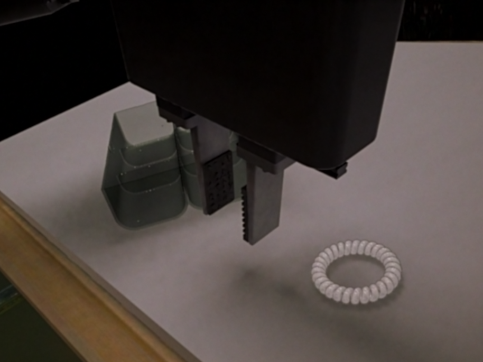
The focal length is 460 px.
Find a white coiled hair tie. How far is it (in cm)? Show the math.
Position in the image: (380, 254)
Edge pixels: (310, 274), (402, 269)
Size in the image = sqrt((402 - 310)^2 + (274 - 269)^2) = 92 px
Real size: about 5.1 cm
Distance = focal length * real size / size in the image = 460 * 5.1 / 92 = 25.5 cm
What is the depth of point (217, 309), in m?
0.28
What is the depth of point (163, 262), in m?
0.33
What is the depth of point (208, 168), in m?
0.26
